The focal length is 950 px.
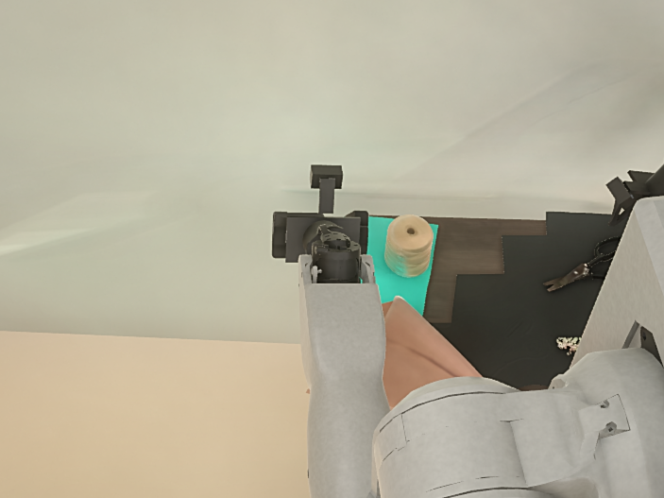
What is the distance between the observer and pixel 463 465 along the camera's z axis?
579 mm

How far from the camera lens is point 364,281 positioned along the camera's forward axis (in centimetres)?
119.9

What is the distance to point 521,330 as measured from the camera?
1509 millimetres

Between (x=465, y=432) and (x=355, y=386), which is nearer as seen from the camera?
(x=465, y=432)

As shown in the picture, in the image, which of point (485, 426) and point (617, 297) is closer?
point (485, 426)

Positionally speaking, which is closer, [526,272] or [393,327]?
[393,327]

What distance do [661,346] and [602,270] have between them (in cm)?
99.6

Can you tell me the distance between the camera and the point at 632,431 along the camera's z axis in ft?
1.88

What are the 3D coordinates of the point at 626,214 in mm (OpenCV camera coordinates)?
(489, -56, 1563)

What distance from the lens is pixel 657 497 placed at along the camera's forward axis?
1.842 feet

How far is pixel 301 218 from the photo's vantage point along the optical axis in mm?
1299

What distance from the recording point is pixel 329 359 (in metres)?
1.09

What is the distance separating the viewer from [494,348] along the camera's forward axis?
4.896 feet

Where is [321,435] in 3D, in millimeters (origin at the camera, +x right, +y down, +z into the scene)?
(-11, 207, 1048)

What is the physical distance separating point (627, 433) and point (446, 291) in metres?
0.98

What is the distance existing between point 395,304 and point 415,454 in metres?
0.84

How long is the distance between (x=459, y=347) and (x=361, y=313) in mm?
418
